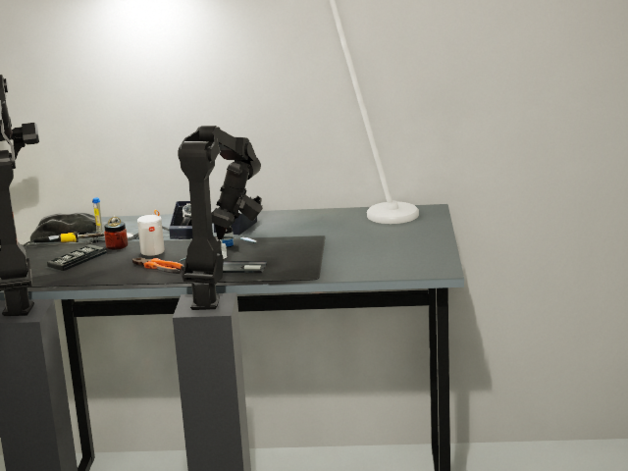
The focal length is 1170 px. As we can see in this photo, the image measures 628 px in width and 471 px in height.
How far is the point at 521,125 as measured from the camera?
3.37 m

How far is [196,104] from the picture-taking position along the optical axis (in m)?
3.38

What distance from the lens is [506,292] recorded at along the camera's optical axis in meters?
3.55

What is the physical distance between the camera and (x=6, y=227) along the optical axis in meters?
2.78

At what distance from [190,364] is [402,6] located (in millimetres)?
1187

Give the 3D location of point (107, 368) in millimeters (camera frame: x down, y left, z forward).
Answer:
(420, 653, 3687)

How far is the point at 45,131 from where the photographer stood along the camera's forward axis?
342.9cm

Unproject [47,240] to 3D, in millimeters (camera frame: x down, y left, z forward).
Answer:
(15, 748, 3279)

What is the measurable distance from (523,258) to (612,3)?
31.02 inches

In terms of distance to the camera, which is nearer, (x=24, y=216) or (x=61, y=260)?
(x=61, y=260)

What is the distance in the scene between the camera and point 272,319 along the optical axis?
360.8 centimetres

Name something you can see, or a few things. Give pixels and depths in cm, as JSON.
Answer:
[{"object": "orange handled pliers", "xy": [150, 263], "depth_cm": 306.3}, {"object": "desk lamp", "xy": [396, 210], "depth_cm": 335.1}, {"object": "shallow rectangular tray", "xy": [235, 265], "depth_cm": 305.5}, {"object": "white canister", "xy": [153, 236], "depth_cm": 314.2}, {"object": "black bit case", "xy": [75, 258], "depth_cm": 313.3}]

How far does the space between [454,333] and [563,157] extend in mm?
637

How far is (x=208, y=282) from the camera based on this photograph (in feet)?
9.13

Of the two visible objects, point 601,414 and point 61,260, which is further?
point 601,414

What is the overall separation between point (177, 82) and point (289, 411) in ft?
3.63

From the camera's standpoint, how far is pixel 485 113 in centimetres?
336.0

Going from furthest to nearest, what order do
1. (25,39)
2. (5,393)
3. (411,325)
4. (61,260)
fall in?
1. (411,325)
2. (25,39)
3. (61,260)
4. (5,393)
